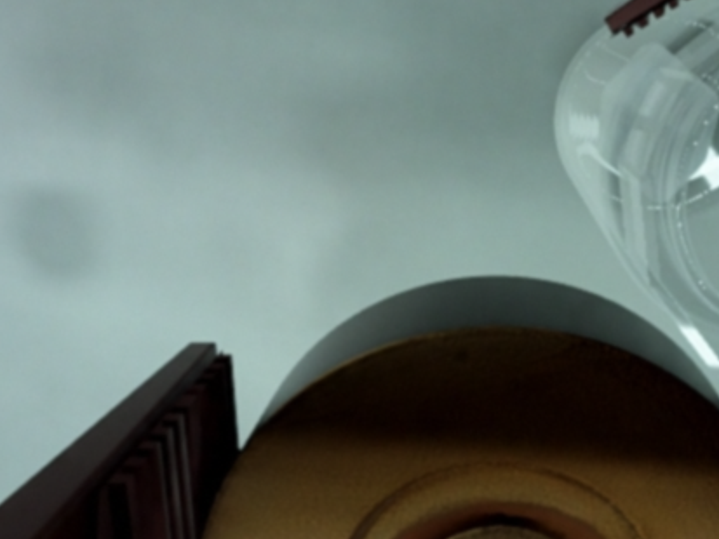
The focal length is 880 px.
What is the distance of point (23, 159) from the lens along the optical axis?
34.0cm

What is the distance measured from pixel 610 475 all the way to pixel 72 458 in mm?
62

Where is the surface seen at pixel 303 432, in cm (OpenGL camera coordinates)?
(-0.7, -2.0, -11.1)

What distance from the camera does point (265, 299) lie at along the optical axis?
34.1 centimetres

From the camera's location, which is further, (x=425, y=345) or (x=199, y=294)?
(x=199, y=294)

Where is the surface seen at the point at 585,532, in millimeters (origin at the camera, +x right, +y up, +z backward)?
(29, -35, -112)

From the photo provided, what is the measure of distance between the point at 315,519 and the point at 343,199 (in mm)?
221

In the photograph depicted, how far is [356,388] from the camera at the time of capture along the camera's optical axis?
109 mm

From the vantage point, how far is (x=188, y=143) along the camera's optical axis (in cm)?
33.0

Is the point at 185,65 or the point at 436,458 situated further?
the point at 185,65

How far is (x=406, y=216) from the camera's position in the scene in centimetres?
32.6

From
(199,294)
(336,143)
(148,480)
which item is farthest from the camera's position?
(199,294)

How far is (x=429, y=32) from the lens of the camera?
1.010 feet

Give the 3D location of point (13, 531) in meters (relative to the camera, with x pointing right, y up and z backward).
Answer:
(-0.031, -0.024, -0.084)

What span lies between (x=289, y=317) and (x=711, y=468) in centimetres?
24.7

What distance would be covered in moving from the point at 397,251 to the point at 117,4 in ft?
0.422

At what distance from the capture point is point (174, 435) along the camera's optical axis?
0.111 m

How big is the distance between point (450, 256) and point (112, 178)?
126mm

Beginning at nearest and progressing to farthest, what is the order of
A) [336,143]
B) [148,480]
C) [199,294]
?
[148,480] → [336,143] → [199,294]

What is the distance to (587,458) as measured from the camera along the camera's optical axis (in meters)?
0.107

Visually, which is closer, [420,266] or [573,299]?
[573,299]

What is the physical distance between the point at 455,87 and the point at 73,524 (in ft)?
0.808

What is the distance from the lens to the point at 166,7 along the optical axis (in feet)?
1.046
